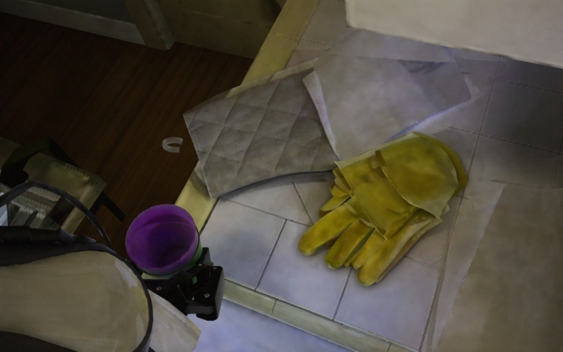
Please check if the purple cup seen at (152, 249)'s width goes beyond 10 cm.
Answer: no
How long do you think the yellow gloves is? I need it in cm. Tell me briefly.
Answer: Best guess, 23.4 cm.
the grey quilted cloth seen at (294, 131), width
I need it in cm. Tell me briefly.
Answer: Just about 20.6 cm.
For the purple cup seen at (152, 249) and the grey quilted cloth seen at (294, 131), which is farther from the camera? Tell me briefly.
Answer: The grey quilted cloth, by depth.
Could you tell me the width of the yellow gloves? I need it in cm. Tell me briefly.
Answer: Just about 15.2 cm.
